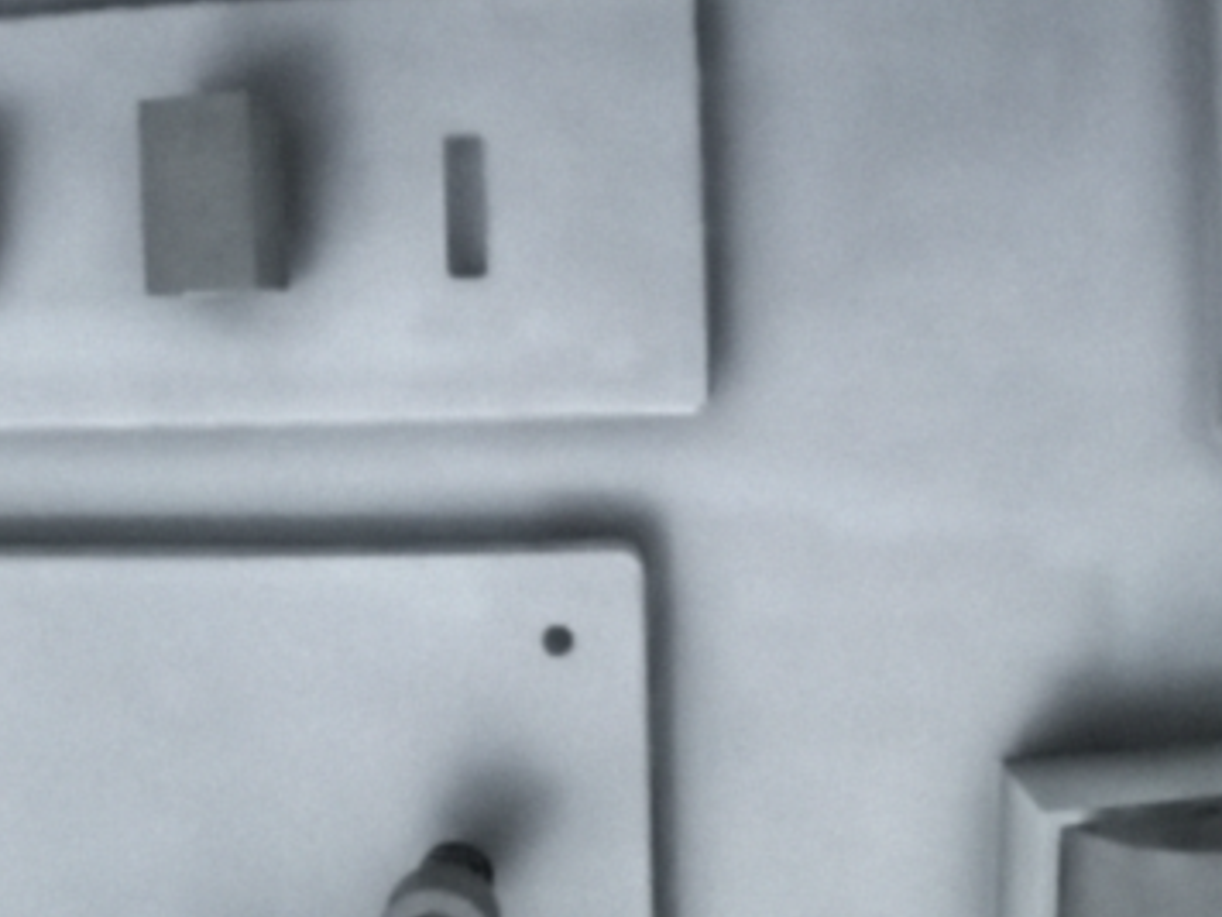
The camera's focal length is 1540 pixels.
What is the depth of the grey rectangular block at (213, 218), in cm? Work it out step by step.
Real size ≈ 2.1 cm
Edge pixels: (208, 93), (217, 294)
Size in the image = √((217 - 208)² + (294 - 93)²) = 201 px
Distance = focal length · real size / size in the image = 1540 · 2.1 / 201 = 16.1 cm
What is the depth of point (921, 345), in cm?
18.2
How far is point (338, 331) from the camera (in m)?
0.17
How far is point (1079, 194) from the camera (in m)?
0.18
